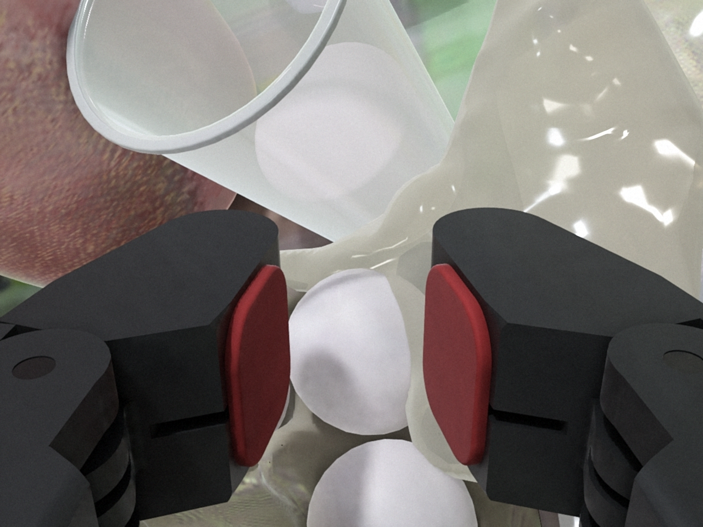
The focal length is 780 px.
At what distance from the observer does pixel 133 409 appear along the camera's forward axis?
127 millimetres

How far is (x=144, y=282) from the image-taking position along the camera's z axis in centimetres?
13.7

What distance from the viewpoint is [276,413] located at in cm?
15.6

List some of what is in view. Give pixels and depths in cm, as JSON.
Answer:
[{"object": "egg", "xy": [357, 336], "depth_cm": 19.7}]

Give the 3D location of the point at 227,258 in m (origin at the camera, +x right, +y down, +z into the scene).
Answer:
(-0.023, -0.001, 0.146)

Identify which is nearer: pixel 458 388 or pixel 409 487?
pixel 458 388

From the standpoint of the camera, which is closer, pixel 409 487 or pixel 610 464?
pixel 610 464

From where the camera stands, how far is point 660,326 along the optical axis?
120mm

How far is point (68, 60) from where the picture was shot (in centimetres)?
20.0

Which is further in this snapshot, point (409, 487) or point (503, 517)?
point (503, 517)

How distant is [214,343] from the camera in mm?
126

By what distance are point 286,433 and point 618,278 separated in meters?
0.11

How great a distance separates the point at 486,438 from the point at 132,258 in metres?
0.07

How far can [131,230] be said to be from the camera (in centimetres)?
25.5

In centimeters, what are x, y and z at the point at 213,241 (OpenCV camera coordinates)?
(-2.7, -0.4, 15.3)

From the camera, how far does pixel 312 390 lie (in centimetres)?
20.4

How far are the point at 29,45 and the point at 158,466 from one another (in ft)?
0.39

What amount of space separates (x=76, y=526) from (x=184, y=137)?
10.4 centimetres
